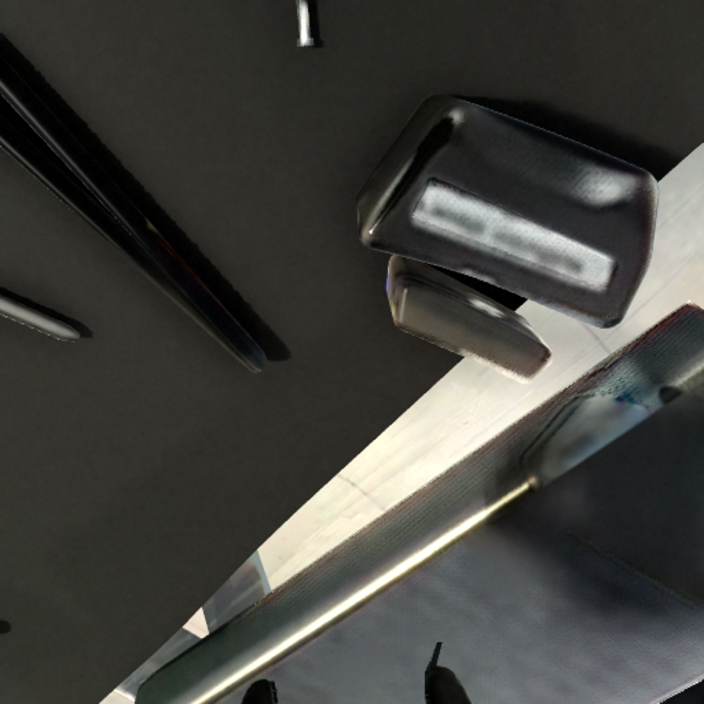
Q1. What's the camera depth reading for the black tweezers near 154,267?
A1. 149 mm

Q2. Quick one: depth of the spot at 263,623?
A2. 191 mm

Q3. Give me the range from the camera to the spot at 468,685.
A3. 185 mm

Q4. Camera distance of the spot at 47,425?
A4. 174 mm

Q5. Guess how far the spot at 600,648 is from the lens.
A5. 181 mm

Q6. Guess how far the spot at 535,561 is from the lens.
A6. 167 mm

